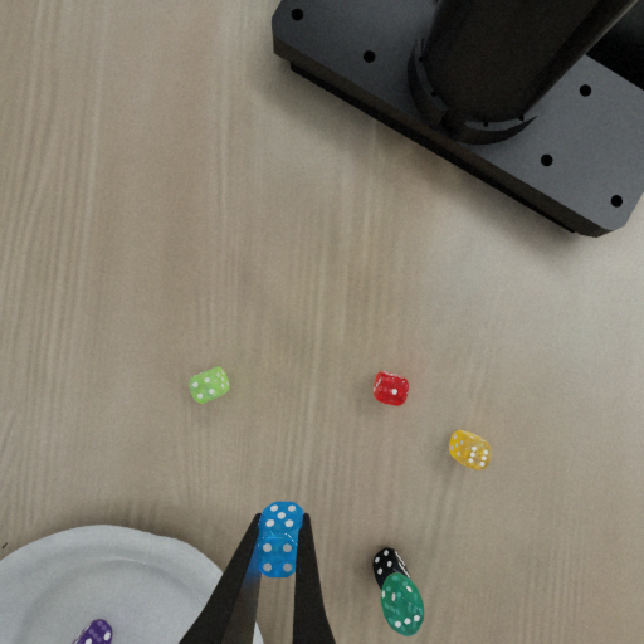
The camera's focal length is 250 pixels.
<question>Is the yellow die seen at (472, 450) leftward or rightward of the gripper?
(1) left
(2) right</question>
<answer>2</answer>
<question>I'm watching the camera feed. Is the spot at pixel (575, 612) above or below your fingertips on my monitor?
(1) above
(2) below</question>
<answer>2</answer>
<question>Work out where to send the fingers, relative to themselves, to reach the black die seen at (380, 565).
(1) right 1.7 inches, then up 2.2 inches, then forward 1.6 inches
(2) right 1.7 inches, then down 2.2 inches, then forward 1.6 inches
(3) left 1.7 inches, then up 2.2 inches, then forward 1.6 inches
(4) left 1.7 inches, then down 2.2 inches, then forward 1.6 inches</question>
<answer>2</answer>
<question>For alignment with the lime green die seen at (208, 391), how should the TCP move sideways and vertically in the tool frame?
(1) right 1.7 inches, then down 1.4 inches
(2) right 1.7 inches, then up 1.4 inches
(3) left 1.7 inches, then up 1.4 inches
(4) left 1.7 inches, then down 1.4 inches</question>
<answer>3</answer>
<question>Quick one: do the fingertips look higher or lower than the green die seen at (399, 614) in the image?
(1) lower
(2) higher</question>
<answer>2</answer>
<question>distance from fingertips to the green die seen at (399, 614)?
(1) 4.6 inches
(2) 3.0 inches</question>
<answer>2</answer>
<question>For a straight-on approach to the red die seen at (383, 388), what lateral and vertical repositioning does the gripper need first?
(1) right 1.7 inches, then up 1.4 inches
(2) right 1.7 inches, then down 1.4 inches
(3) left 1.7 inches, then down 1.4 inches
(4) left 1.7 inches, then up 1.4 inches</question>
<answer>1</answer>
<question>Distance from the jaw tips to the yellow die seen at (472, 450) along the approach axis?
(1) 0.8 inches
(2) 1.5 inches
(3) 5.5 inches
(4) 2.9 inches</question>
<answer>2</answer>
